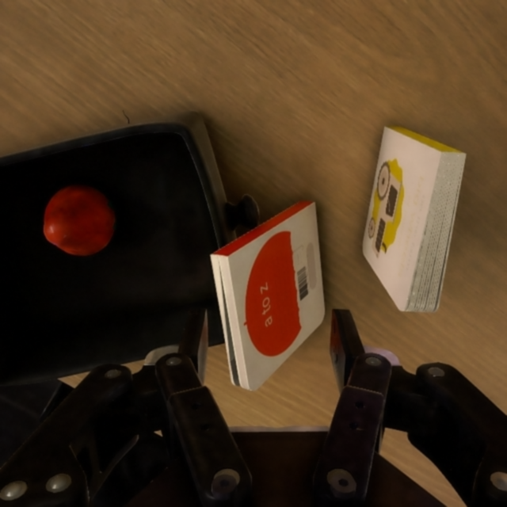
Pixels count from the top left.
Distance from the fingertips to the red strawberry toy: 152 millimetres.
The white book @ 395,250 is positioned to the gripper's right.
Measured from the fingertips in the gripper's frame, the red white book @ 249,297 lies 8 millimetres to the left, 20 millimetres down and 73 millimetres forward.
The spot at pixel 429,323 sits 218 millimetres from the gripper's fingertips.
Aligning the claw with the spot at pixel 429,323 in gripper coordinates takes 129 millimetres to the right and 82 millimetres down.
